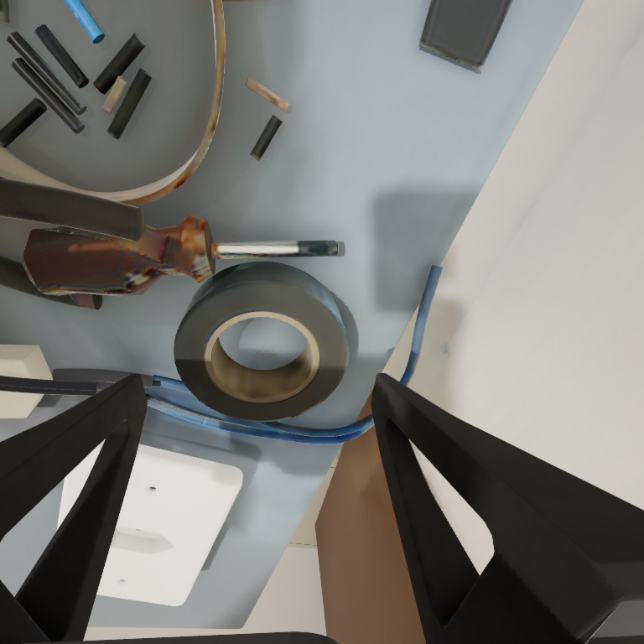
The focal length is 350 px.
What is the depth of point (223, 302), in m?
0.115
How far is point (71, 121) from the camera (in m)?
0.100
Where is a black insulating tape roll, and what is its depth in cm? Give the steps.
Location: (225, 383)
Edge pixels: (187, 309), (342, 377)
Span in the image = √((342 - 187)² + (377 - 309)²) = 169 px
Real span ≈ 6.3 cm
Distance from the camera = focal length · real span / span in the image = 350 · 6.3 / 169 = 13.0 cm
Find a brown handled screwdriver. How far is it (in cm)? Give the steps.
Location: (75, 266)
Edge pixels: (23, 267), (337, 240)
Span in the image = √((337 - 23)² + (267 - 240)²) = 315 px
Real span ≈ 9.5 cm
Distance from the camera = focal length · real span / span in the image = 350 · 9.5 / 315 = 10.6 cm
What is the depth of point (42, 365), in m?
0.143
